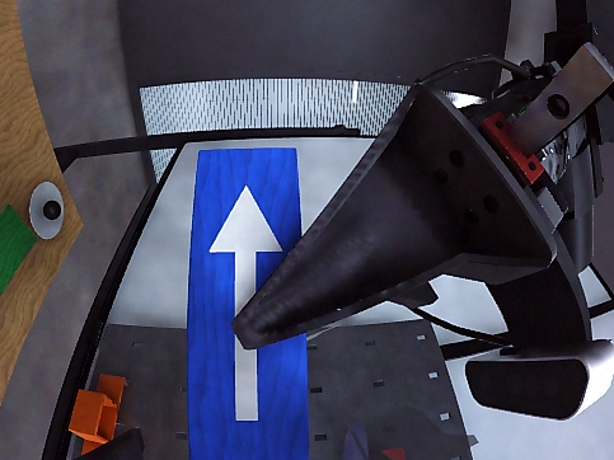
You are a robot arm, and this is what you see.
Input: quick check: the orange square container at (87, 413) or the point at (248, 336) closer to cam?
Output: The point at (248, 336)
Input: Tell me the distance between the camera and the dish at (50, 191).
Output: 215 millimeters
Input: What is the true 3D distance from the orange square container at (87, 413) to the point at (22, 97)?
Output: 282 millimeters
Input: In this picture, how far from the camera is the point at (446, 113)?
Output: 74 millimeters
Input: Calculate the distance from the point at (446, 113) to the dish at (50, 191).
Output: 300 millimeters
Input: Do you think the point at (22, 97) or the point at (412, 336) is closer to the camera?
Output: The point at (22, 97)
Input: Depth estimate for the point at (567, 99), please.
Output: 50 millimeters
